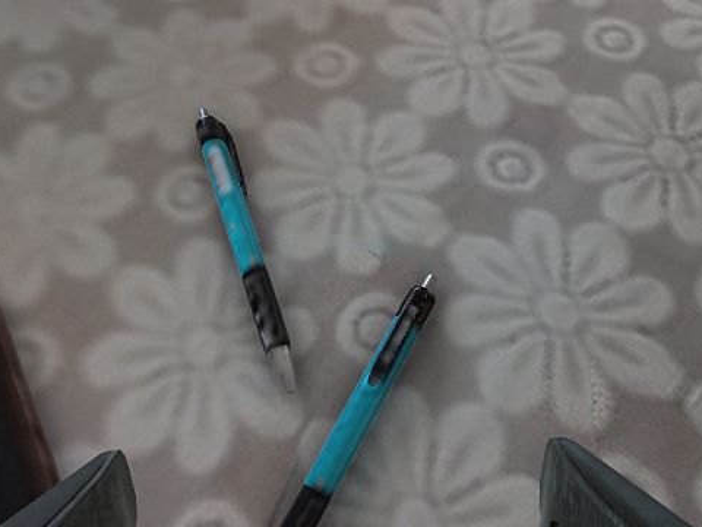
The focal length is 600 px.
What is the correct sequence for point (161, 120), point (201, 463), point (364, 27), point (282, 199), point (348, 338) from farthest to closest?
point (364, 27) → point (161, 120) → point (282, 199) → point (348, 338) → point (201, 463)

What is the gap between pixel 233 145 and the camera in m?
0.264

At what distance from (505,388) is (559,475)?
0.136 m

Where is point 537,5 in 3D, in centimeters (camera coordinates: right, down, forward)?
(9.7, -13.4, 31.1)

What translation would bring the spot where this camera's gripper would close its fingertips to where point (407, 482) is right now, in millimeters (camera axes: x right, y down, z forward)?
(22, 40, 109)

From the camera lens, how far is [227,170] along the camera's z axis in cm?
25.4

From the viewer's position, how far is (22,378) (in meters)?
0.218

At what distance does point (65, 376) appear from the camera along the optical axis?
8.82 inches

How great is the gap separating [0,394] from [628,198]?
0.259 m

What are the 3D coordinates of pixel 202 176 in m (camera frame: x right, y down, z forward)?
(-0.066, -0.039, 0.265)

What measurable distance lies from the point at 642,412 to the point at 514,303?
5.9 cm

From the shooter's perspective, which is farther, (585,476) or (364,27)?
(364,27)

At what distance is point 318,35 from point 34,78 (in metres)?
0.142

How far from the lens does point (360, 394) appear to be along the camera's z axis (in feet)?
0.685

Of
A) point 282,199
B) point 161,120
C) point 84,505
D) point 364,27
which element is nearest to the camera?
point 84,505

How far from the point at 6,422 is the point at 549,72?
0.275 m

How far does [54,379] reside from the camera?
22.4 cm

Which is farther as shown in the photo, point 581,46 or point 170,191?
point 581,46

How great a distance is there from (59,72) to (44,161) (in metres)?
0.055

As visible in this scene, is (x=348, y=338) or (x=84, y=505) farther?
(x=348, y=338)

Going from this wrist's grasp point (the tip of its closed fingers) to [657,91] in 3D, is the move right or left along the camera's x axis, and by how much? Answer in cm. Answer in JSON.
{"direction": "right", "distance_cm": 14.8}

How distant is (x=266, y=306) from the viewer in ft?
0.736

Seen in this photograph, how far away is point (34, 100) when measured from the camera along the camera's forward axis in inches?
11.32

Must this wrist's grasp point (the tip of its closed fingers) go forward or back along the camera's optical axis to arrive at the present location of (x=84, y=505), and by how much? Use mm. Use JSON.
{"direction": "back", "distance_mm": 18}

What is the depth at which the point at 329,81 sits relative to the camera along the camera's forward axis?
290mm

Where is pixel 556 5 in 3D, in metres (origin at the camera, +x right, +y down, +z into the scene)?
(0.107, -0.134, 0.311)

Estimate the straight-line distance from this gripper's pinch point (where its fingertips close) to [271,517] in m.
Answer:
0.119
